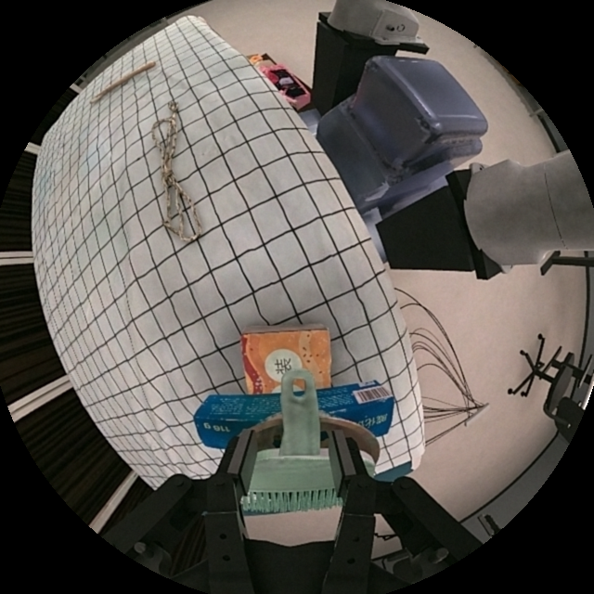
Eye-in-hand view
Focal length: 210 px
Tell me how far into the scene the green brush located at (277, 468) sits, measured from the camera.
About 12.0cm from the camera.

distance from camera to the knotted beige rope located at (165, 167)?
22.7cm.

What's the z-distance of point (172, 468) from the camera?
About 31.3cm from the camera.

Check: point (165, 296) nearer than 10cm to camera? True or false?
False

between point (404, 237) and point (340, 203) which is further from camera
It's point (404, 237).

